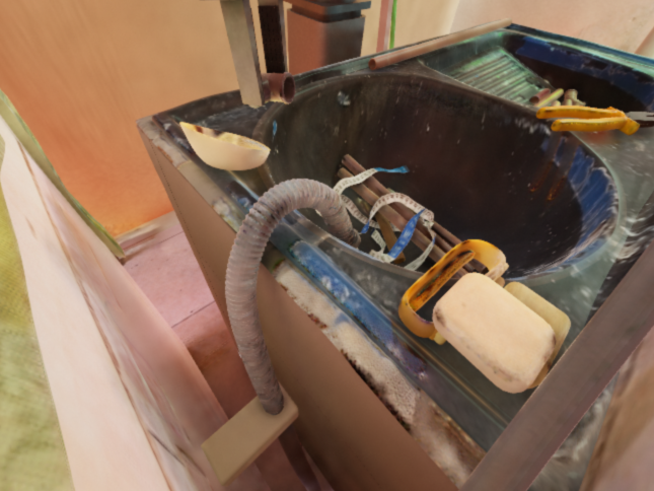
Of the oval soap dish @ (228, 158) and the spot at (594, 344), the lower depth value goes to the spot at (594, 344).
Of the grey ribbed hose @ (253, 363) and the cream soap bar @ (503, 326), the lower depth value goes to the cream soap bar.
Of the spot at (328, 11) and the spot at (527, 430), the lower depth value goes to the spot at (527, 430).
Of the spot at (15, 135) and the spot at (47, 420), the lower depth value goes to the spot at (47, 420).
